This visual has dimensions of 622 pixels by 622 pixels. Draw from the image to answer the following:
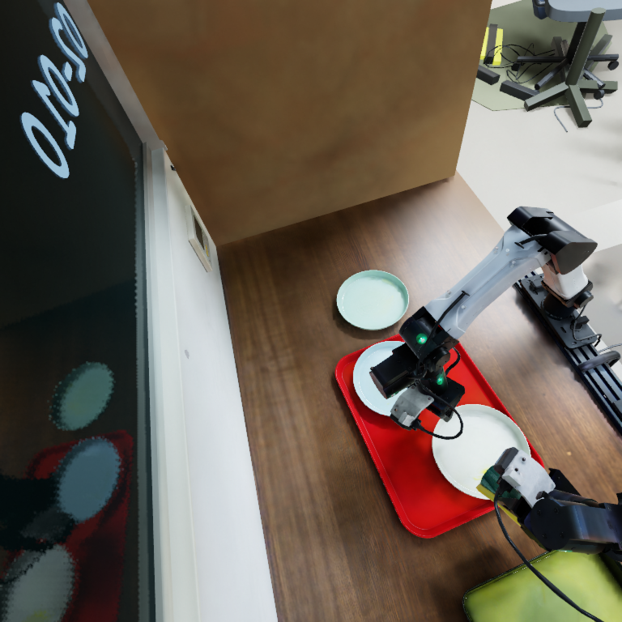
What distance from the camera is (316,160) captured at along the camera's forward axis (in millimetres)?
1082

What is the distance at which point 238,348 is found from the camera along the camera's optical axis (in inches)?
40.81

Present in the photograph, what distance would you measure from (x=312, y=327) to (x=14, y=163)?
725 millimetres

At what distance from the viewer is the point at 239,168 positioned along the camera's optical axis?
3.410 feet

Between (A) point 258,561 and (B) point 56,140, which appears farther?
(A) point 258,561

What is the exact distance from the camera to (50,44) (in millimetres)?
586

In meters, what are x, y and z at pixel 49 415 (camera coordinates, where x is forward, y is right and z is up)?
(0.354, -0.231, -0.093)

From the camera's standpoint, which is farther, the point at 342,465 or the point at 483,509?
the point at 342,465

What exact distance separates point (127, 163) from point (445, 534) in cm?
92.9

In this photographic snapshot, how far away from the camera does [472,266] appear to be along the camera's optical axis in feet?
3.502

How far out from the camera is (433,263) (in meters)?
1.092

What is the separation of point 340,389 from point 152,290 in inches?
18.84

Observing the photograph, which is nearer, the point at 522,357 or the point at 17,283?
the point at 17,283

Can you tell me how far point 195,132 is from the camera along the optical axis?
36.67 inches

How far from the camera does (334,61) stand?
2.888 feet

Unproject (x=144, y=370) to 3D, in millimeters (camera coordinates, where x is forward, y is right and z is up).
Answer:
(571, -238, -85)

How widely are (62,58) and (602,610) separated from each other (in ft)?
4.021
